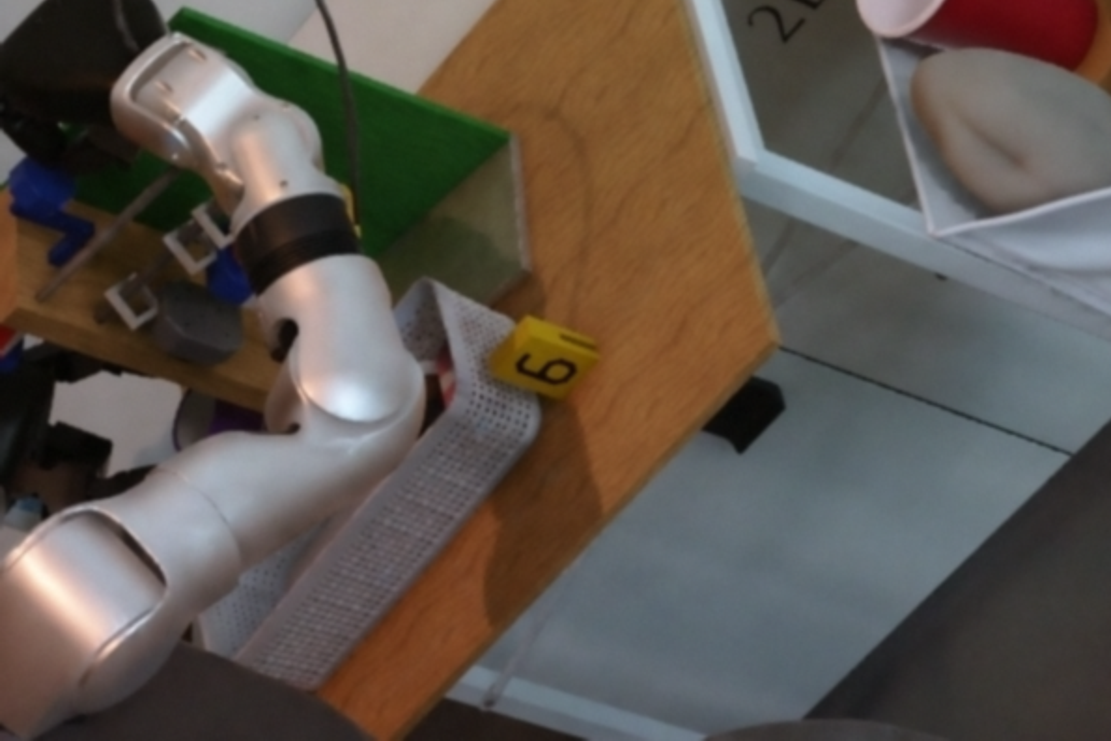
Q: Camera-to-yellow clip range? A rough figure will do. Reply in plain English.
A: The depth of the yellow clip is 2.5 m.
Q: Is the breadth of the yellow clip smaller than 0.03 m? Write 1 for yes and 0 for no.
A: 0
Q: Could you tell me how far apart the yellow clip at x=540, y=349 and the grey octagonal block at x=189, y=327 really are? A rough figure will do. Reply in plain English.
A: The straight-line distance between the yellow clip at x=540, y=349 and the grey octagonal block at x=189, y=327 is 0.2 m.
